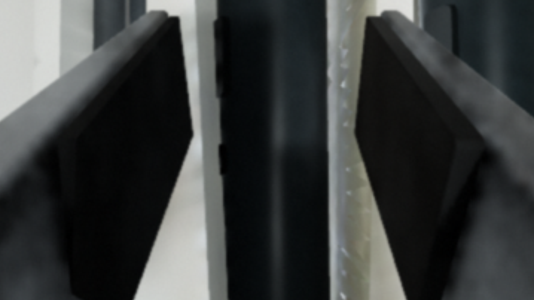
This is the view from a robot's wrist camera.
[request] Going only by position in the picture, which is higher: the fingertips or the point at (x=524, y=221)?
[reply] the fingertips
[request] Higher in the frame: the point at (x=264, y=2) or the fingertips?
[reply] the point at (x=264, y=2)
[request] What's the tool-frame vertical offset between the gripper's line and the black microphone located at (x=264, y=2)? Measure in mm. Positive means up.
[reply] +10
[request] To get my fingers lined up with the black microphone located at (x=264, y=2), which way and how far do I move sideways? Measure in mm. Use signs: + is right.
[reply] -3
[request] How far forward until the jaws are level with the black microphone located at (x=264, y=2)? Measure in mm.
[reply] 31
